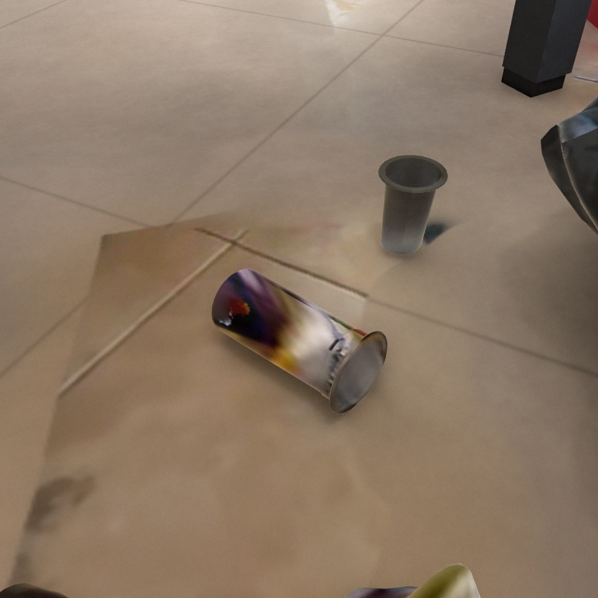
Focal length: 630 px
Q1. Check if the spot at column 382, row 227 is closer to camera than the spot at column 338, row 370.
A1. nope

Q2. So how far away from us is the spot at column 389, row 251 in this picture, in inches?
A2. about 15.5 in

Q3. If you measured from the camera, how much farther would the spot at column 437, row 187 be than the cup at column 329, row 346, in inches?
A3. about 2.5 in

